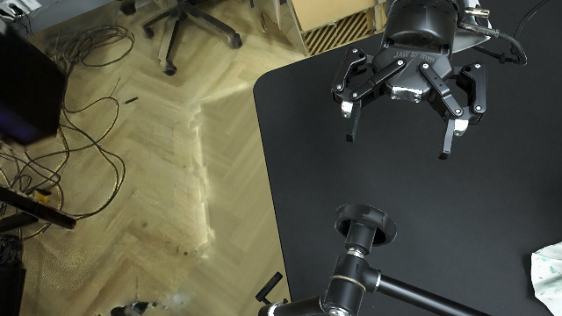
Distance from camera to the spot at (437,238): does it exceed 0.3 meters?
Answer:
Yes.
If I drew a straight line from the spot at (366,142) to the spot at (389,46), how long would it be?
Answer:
0.333 meters.
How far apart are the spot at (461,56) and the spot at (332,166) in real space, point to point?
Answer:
0.342 meters.
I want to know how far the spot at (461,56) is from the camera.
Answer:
0.760 meters.
